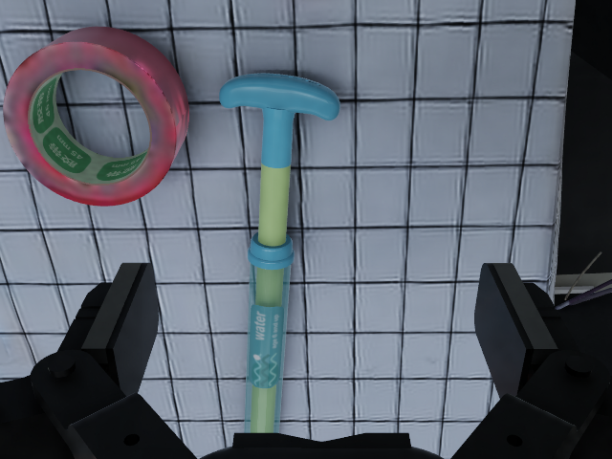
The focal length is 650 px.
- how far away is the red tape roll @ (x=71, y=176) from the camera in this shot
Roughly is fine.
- Close to 17 inches.
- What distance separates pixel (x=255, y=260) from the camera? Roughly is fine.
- Pixel (x=255, y=260) sits about 18 inches away.
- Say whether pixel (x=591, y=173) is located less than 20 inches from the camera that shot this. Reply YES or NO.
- NO
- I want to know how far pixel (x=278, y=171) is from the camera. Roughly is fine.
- 17 inches or so.
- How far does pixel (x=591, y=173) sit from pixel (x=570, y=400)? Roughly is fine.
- My estimate is 41 inches.
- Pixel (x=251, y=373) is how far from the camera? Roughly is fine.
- Close to 20 inches.
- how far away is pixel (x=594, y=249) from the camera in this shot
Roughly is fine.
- It's 45 inches away.
